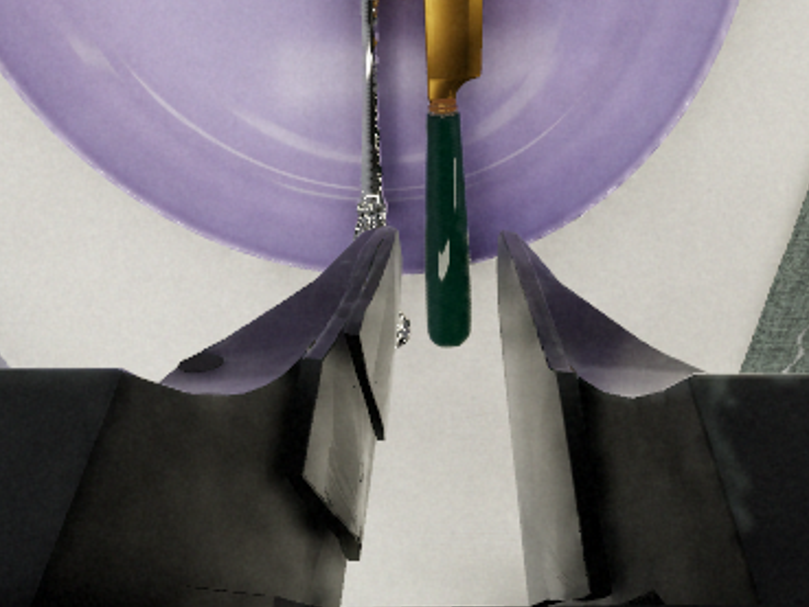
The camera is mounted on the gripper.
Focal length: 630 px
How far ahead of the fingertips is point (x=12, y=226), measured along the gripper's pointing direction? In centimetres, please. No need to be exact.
5 cm
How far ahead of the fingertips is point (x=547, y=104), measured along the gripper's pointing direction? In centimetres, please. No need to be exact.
6 cm
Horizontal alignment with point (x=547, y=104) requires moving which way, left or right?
right
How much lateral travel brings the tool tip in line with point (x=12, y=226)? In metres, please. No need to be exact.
0.17 m to the left
